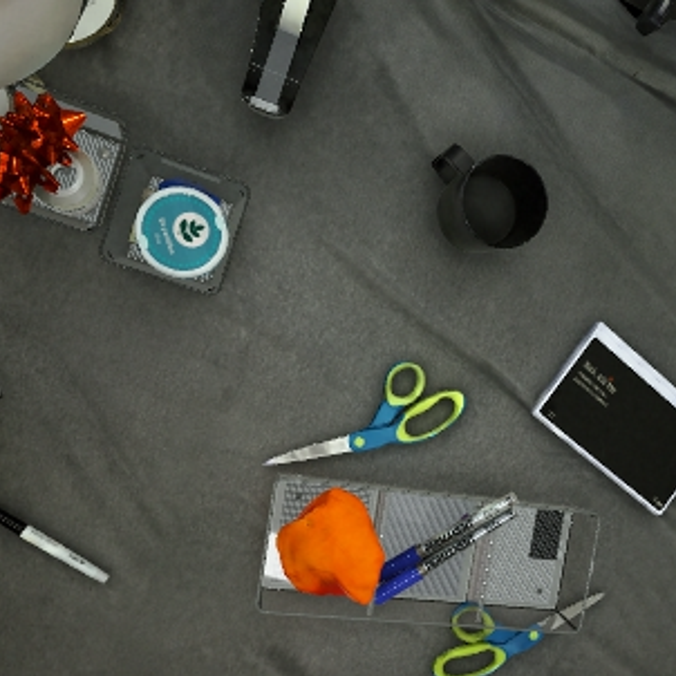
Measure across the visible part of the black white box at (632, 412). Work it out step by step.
Actual size ≈ 12.2 cm
Endpoints: (591, 463), (662, 376)
Size in the image = √((662 - 591)² + (463 - 376)²) = 112 px
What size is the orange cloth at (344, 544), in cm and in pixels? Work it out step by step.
Actual size ≈ 10.2 cm
Endpoints: (277, 532), (382, 552)
Size in the image = √((382 - 277)² + (552 - 532)²) = 107 px
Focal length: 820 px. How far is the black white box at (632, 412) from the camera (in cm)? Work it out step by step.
Distance = focal length × actual size / size in the image = 820 × 12.2 / 112 = 89.3 cm
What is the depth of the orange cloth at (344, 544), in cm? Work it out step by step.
Distance = focal length × actual size / size in the image = 820 × 10.2 / 107 = 78.2 cm
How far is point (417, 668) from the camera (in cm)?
86.0
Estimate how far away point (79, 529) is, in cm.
75.9
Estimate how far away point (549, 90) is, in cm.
82.9
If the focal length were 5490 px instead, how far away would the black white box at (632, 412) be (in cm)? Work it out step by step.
Distance = focal length × actual size / size in the image = 5490 × 12.2 / 112 = 598.0 cm
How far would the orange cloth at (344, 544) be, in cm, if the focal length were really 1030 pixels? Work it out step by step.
Distance = focal length × actual size / size in the image = 1030 × 10.2 / 107 = 98.2 cm
